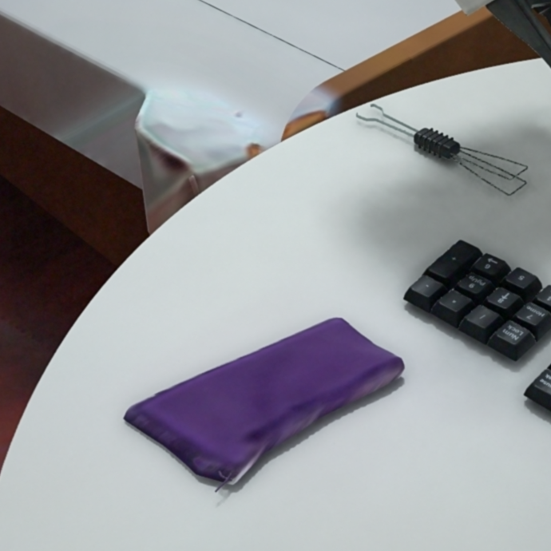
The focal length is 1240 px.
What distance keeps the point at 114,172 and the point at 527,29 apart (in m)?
0.893

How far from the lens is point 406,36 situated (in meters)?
1.462

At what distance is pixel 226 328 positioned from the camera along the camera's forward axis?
2.141ft

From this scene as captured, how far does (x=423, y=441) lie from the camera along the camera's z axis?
58.9 cm

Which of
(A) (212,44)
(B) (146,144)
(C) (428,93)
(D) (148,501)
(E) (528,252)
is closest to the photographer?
(D) (148,501)

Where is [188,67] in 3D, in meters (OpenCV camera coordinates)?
(-0.100, -0.239, 1.428)

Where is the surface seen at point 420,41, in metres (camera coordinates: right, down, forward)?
(0.151, -0.244, 1.298)

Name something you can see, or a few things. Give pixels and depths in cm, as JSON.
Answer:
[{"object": "wire keycap puller", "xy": [448, 144], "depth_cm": 75.4}, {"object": "numpad asterisk keycap", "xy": [449, 313], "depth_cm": 64.1}, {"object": "numpad slash keycap", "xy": [477, 328], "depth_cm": 63.2}]

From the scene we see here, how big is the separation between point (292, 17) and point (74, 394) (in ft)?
3.175

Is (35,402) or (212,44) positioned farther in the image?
(212,44)

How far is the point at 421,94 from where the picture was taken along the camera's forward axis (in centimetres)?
81.6

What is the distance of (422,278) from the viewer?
2.163 ft

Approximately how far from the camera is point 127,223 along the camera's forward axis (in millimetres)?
1625

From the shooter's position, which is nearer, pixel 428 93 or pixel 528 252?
pixel 528 252

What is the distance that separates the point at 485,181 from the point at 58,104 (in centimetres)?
92.0

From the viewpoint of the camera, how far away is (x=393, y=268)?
0.684 meters

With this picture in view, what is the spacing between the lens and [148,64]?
56.54 inches

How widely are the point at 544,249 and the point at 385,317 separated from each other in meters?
0.106
